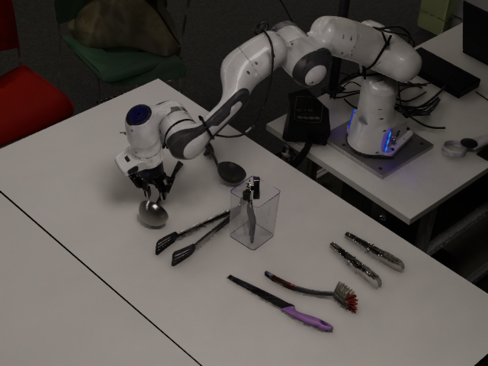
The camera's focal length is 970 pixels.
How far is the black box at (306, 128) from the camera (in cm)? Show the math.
True size ≈ 14.9 cm
Endpoints: (284, 126), (330, 132)
Size in the image = √((330 - 284)² + (132 - 126)²) = 46 px
Depth = focal length · true size / size in the image = 970 · 14.9 / 46 = 314.2 cm
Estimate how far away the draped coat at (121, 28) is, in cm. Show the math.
True size ≈ 45.4 cm
Endpoints: (68, 28), (176, 28)
Size in the image = 176 - 68 = 108 px
Depth = focal length · true size / size in the image = 970 · 45.4 / 108 = 407.8 cm
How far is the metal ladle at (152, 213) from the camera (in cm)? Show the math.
True size ≈ 7.8 cm
Endpoints: (147, 200), (158, 225)
Size in the image = √((158 - 147)² + (225 - 200)²) = 27 px
Depth = focal length · true size / size in the image = 970 · 7.8 / 27 = 280.2 cm
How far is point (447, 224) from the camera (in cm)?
329.1
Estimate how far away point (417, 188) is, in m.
2.950
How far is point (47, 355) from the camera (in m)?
2.376
